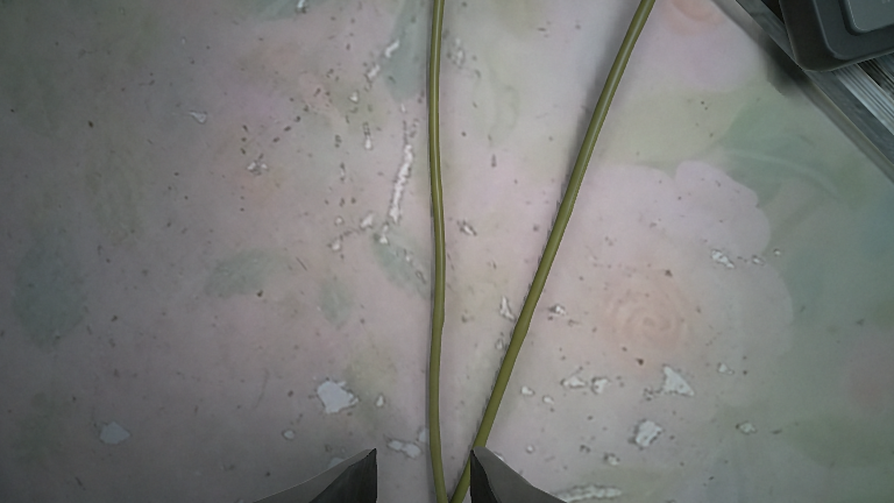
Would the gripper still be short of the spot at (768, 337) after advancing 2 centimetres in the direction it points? yes
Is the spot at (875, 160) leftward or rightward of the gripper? right
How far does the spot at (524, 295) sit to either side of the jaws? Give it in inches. right by 1.5 inches
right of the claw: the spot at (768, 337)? yes
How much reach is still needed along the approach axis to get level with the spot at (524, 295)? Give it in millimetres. 54 millimetres
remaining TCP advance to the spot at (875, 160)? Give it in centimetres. 5.6 centimetres
